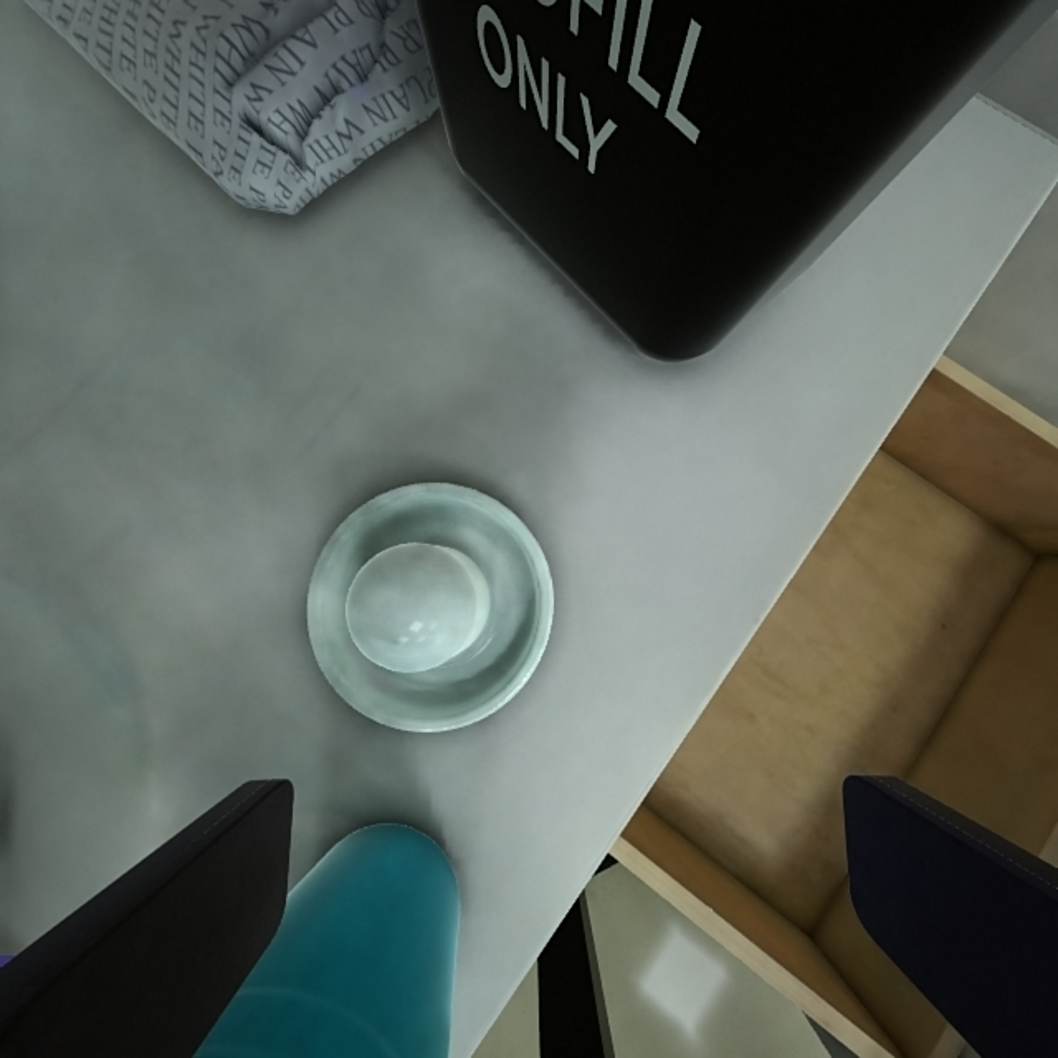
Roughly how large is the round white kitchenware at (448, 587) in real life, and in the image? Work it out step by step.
True size: about 9.7 cm
Edges: (341, 695), (518, 518)
Size in pixels = sqrt((518 - 341)^2 + (695 - 518)^2) = 250 px
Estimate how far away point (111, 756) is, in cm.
17.8
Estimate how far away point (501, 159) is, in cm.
16.4
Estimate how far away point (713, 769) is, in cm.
33.1
